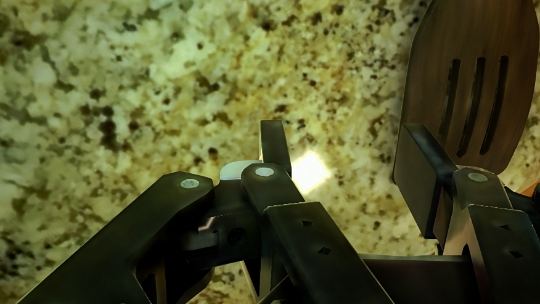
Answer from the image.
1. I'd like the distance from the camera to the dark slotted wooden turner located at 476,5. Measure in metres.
It's roughly 0.243 metres from the lens.
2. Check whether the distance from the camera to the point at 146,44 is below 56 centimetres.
Yes.
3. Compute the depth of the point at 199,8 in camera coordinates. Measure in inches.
9.1 inches, roughly.
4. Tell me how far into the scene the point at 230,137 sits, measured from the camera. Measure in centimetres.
It's about 25.7 centimetres away.
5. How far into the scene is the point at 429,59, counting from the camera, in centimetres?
Depth: 24.8 centimetres.
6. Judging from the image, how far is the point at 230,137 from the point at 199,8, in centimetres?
Roughly 6.5 centimetres.
